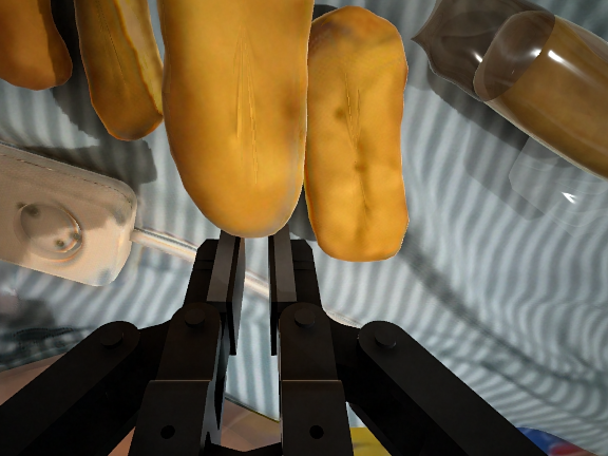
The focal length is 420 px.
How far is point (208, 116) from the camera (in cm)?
10.1
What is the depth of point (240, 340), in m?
0.276
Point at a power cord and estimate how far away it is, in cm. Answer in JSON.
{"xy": [168, 246], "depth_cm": 23.9}
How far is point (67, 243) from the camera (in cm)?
22.8
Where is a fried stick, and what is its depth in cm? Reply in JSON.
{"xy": [240, 139], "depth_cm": 10.4}
